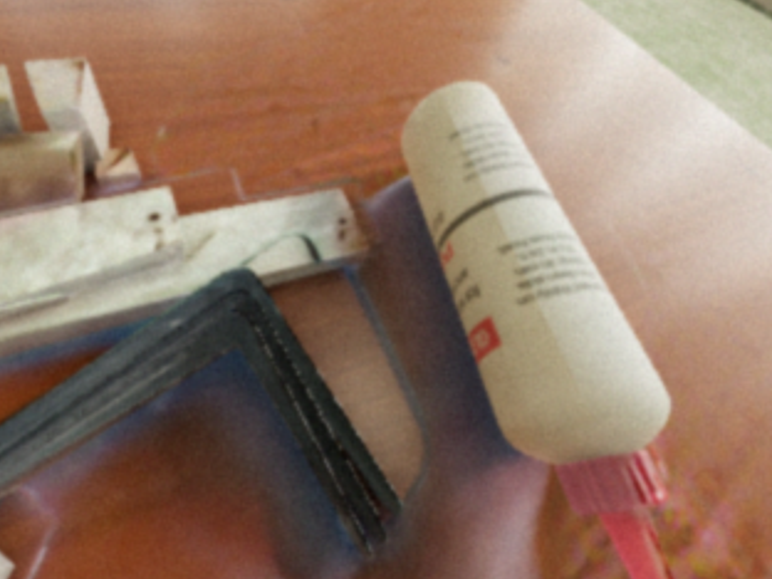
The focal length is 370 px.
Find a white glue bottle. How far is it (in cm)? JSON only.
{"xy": [518, 298], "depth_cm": 14.4}
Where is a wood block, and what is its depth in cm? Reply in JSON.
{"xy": [60, 107], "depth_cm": 16.7}
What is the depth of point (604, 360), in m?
0.126
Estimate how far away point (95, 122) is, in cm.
18.8
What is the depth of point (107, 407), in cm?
12.9
